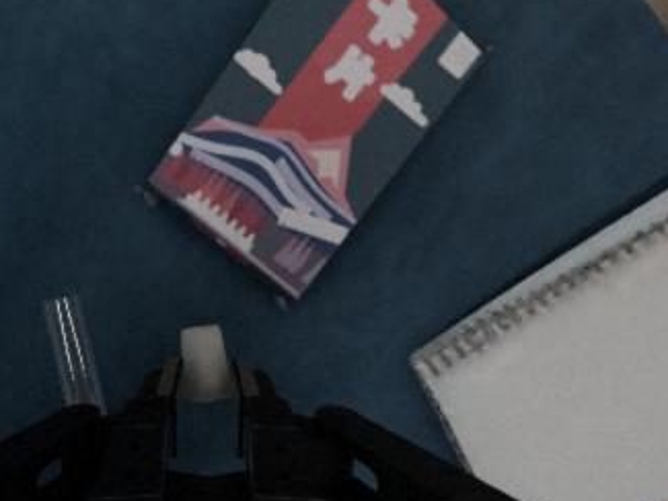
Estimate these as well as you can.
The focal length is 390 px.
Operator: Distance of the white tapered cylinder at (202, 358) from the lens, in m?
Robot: around 0.13 m
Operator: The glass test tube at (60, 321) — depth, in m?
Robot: around 0.16 m
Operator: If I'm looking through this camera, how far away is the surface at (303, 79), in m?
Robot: around 0.20 m
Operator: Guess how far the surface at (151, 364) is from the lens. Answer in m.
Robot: around 0.19 m
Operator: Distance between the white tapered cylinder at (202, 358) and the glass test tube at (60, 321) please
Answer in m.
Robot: around 0.09 m
